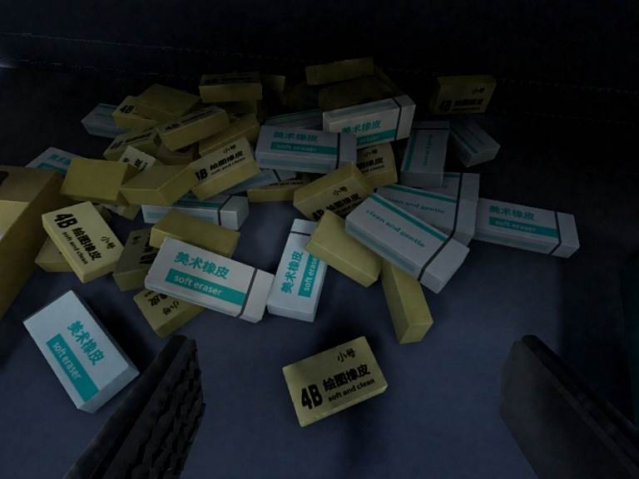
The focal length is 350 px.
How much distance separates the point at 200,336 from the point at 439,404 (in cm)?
10.7

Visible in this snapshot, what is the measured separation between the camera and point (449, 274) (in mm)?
142

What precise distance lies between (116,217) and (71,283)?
44mm

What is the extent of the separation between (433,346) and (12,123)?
0.32 metres

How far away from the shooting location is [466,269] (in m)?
0.18

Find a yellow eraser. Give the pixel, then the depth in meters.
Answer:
(318,377), 0.140 meters

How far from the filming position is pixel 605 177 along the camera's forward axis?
22.0 centimetres

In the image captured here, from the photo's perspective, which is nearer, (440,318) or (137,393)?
(137,393)

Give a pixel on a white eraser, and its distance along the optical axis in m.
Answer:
(235, 289), 0.155 m

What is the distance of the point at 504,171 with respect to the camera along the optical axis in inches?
8.79

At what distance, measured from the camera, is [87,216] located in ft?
0.58

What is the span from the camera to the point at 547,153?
0.23 meters

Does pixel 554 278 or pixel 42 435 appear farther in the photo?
pixel 554 278

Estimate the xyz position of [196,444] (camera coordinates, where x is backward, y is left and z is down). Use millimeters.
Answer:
(-136, 47, 79)

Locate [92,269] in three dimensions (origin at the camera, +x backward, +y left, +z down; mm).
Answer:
(-164, 106, 14)

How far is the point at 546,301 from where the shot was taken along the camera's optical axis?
0.17 metres

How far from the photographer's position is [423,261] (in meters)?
0.14

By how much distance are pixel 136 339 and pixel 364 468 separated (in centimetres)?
11.2

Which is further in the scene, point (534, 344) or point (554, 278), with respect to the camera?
point (554, 278)
